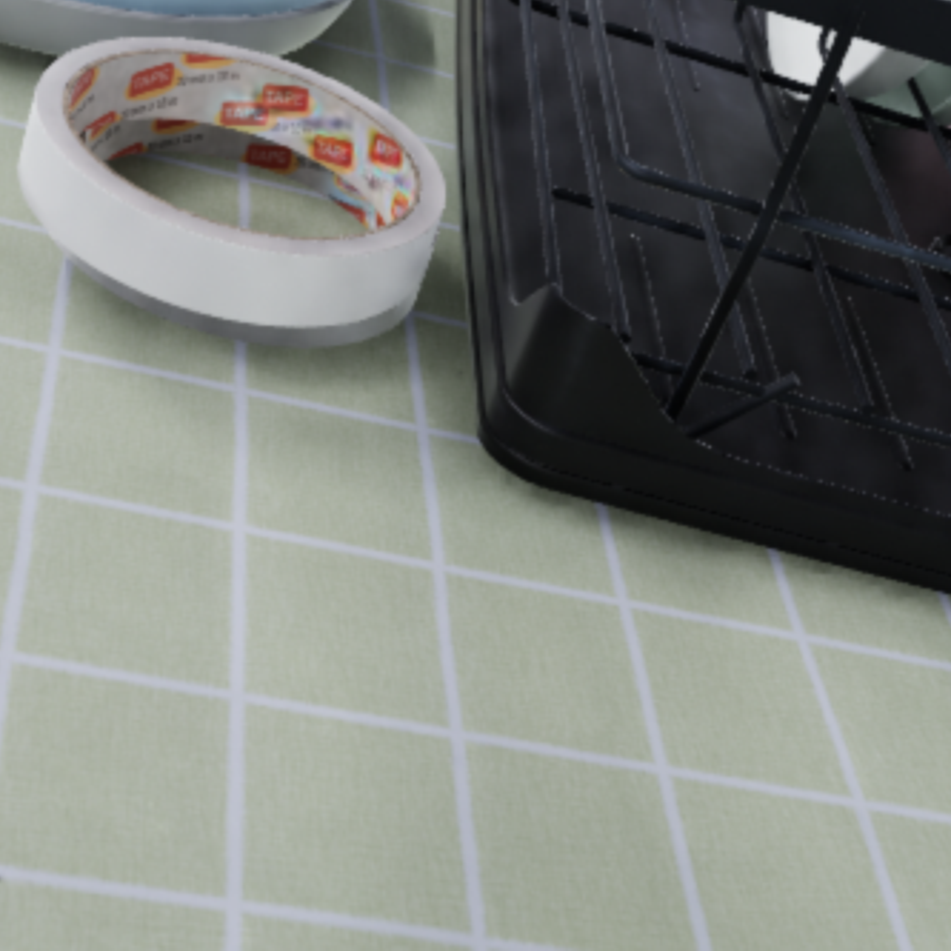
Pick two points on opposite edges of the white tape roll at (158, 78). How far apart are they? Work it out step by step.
True size ≈ 8.8 cm
Edge pixels: (25, 131), (435, 234)
Size in the image = √((435 - 25)² + (234 - 131)²) = 423 px
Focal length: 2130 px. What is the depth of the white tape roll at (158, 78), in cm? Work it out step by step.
Depth = focal length × true size / size in the image = 2130 × 8.8 / 423 = 44.3 cm
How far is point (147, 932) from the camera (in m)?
0.315
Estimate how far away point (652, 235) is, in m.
0.550
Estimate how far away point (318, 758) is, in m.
0.359
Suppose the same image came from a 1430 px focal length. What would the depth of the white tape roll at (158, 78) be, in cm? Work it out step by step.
Depth = focal length × true size / size in the image = 1430 × 8.8 / 423 = 29.7 cm
